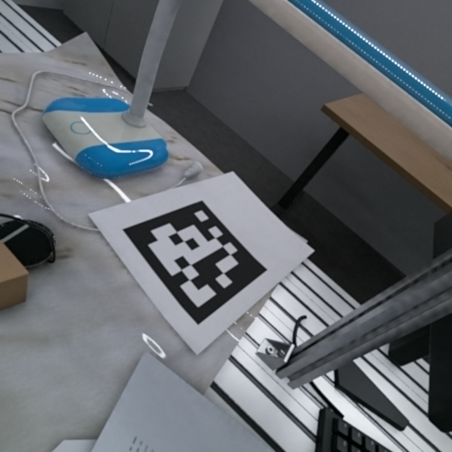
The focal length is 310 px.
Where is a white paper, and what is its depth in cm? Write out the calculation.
Position in the image: (180, 240)
Endpoints: (158, 193), (255, 302)
Span in pixels = √((255 - 158)² + (302 - 193)²) = 146 px
True span ≈ 21.8 cm
Distance = focal length × true span / span in pixels = 310 × 21.8 / 146 = 46.3 cm
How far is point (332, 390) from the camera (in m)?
0.411
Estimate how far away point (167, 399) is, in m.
0.289
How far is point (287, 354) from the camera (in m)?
0.377
